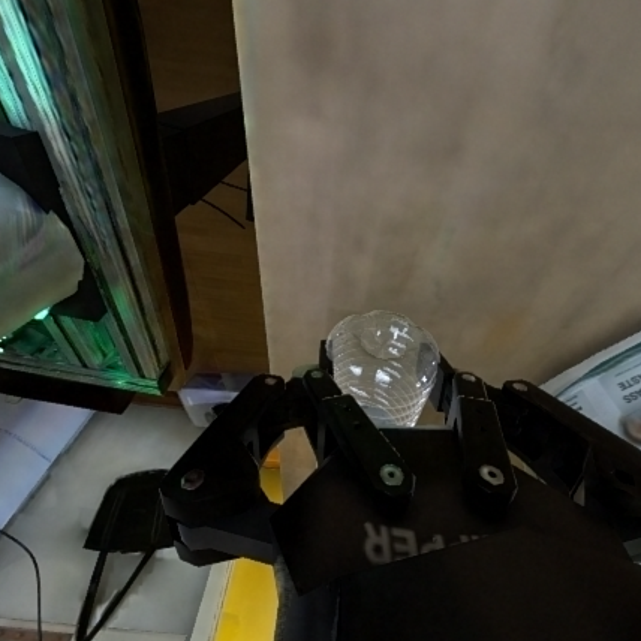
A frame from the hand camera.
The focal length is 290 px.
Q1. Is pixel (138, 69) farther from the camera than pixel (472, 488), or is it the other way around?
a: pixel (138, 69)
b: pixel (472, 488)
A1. a

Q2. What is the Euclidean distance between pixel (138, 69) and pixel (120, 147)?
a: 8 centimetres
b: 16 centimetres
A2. a

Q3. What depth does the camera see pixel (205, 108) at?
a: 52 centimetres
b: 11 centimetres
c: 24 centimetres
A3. a

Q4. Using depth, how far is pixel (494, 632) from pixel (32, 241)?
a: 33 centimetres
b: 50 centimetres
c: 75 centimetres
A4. a

